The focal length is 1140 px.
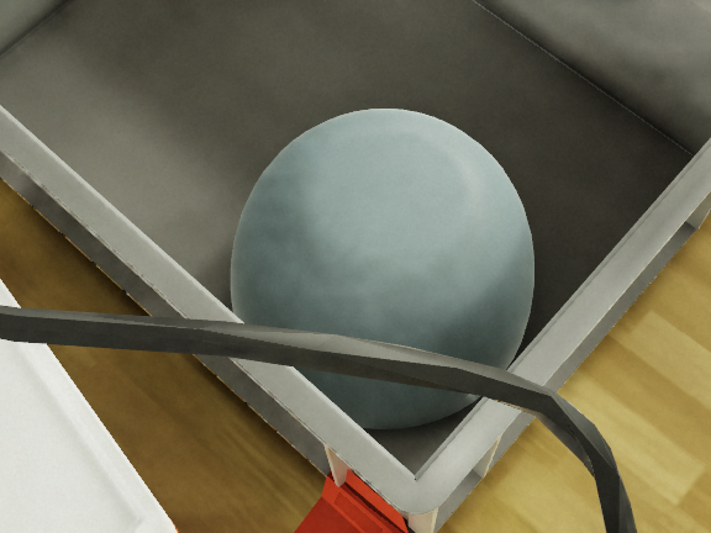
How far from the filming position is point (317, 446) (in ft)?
1.869

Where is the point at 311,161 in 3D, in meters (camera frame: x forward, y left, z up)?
(0.533, 0.020, 0.049)

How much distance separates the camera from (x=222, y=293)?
0.610 meters

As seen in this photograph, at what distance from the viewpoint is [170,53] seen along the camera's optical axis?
26.71 inches

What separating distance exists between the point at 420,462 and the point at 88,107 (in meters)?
0.282

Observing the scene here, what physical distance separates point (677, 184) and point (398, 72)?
221mm

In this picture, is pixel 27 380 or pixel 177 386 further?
pixel 177 386

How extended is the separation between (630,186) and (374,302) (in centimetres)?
20.6

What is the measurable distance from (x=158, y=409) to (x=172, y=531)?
0.328 metres

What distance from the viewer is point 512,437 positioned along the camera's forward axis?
1.882ft

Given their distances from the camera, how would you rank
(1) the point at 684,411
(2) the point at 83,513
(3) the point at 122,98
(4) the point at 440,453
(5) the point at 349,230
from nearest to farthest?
(2) the point at 83,513, (4) the point at 440,453, (5) the point at 349,230, (1) the point at 684,411, (3) the point at 122,98

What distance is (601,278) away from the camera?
0.482m

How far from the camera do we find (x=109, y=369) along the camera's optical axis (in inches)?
23.44

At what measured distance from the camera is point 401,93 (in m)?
0.668

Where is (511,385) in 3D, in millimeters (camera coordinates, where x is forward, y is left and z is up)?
(169, -23, -18)

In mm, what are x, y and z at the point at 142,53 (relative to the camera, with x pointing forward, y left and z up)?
(678, 127, 127)

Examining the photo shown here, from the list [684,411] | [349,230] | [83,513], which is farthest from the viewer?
[684,411]

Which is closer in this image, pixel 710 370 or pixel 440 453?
pixel 440 453

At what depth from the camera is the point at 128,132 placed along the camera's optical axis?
0.654 m

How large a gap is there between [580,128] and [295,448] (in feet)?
0.815

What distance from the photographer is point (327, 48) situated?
0.681 m

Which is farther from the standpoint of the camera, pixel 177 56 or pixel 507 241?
pixel 177 56

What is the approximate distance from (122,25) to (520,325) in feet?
1.008
